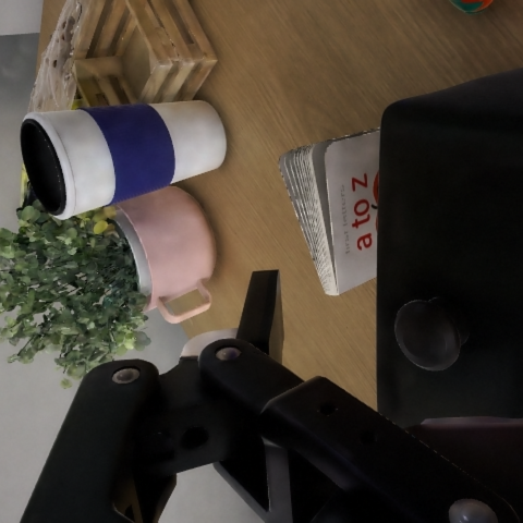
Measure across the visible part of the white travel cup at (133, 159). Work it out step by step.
True size ≈ 7.8 cm
Edges: (117, 104), (144, 193)
Size in pixels = √((144 − 117)² + (193 − 104)²) = 93 px
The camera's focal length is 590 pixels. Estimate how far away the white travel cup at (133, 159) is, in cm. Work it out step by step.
Distance = focal length × true size ÷ size in pixels = 590 × 7.8 ÷ 93 = 49.5 cm
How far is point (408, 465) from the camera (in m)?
0.08
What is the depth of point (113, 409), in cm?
10.0
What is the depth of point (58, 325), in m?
0.54
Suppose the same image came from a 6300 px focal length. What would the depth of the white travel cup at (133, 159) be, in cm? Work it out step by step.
Distance = focal length × true size ÷ size in pixels = 6300 × 7.8 ÷ 93 = 528.4 cm
